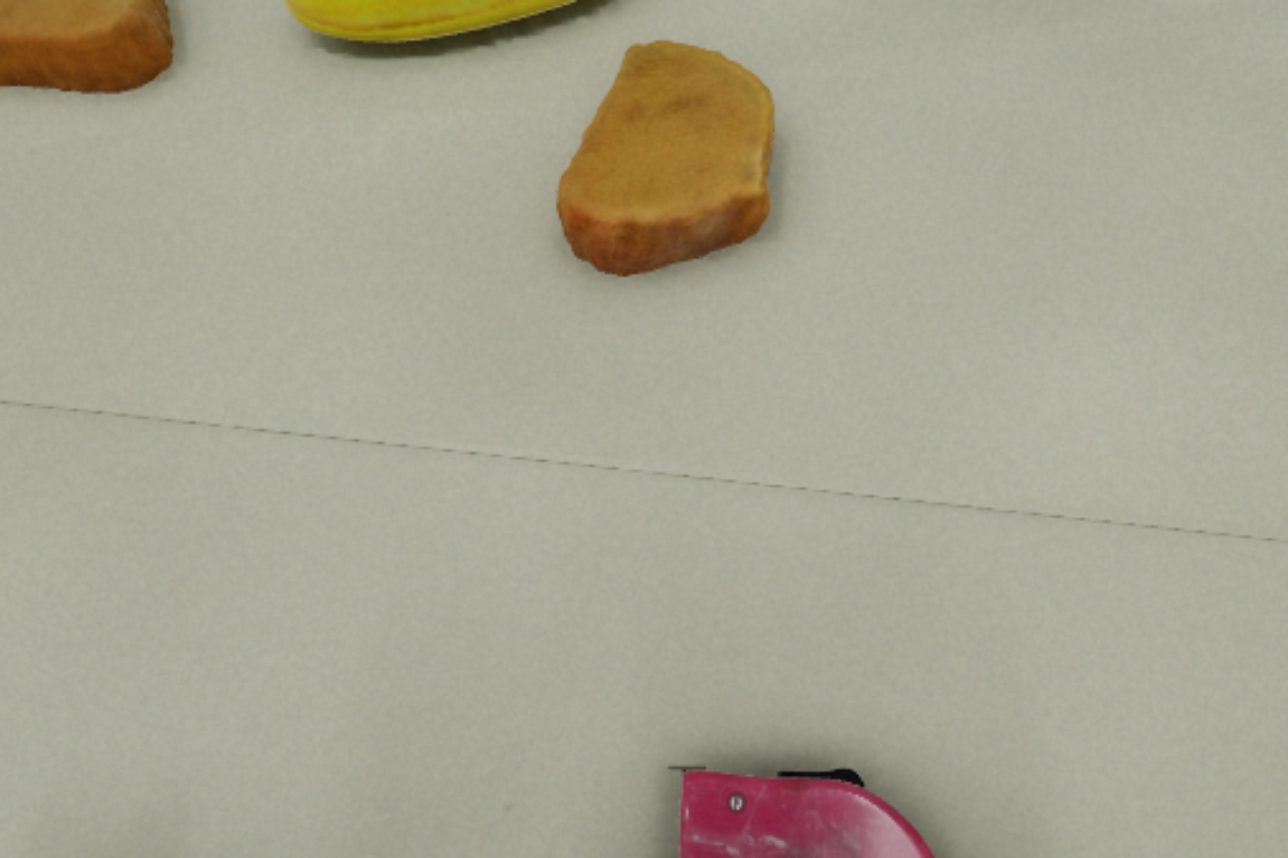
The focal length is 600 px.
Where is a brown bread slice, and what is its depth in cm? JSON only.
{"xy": [687, 138], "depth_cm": 24.0}
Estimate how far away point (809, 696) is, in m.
0.164
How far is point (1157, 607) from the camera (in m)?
0.176
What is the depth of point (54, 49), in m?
0.272
